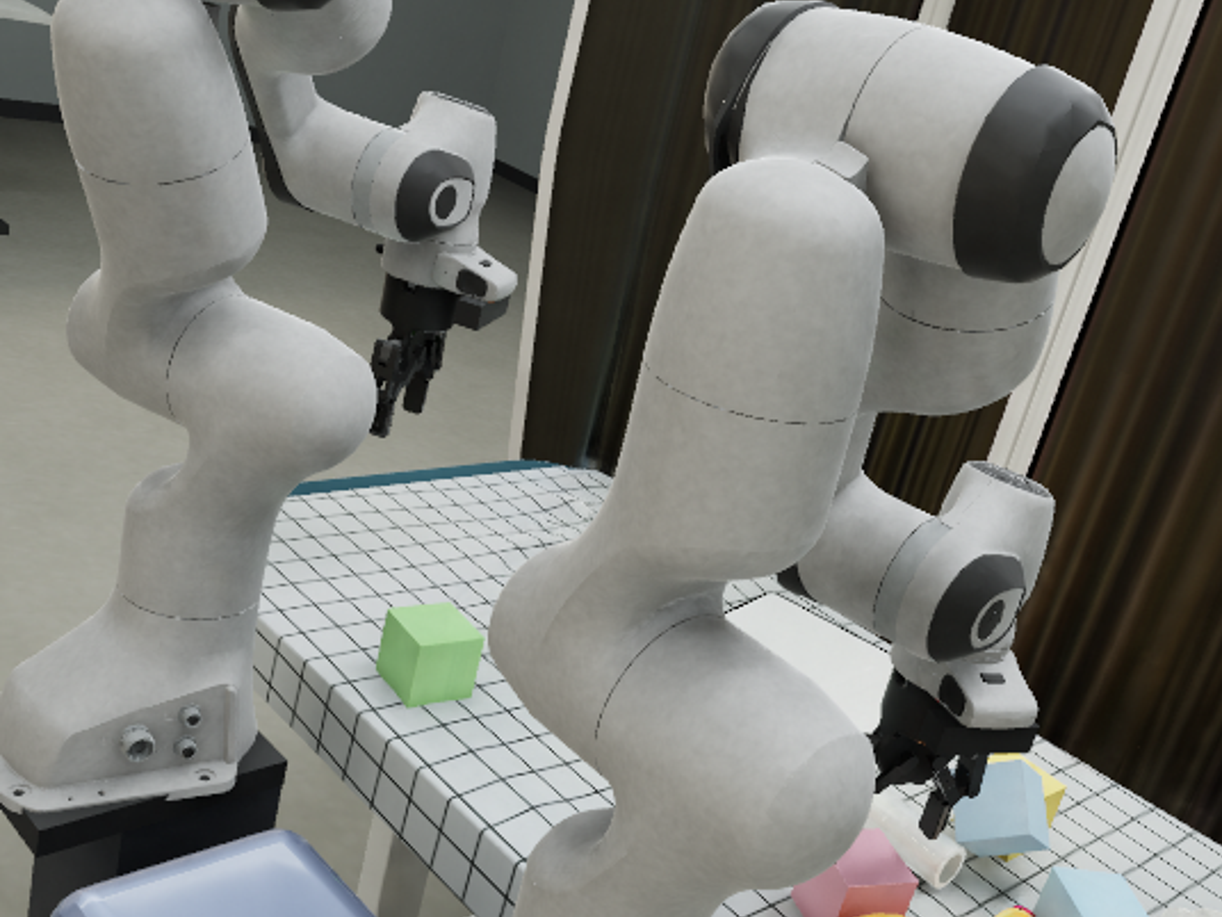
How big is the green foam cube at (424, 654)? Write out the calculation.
Actual size ≈ 11.0 cm
Endpoints: (376, 660), (482, 649)
Size in pixels = √((482 − 376)² + (660 − 649)²) = 107 px
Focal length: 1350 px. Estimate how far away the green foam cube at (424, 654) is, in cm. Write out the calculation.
Depth = focal length × actual size / size in pixels = 1350 × 11.0 / 107 = 138.8 cm
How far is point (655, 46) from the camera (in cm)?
208.3
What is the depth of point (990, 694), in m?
1.014
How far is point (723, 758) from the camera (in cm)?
66.0
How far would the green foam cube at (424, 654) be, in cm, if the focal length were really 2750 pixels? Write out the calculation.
Depth = focal length × actual size / size in pixels = 2750 × 11.0 / 107 = 282.7 cm
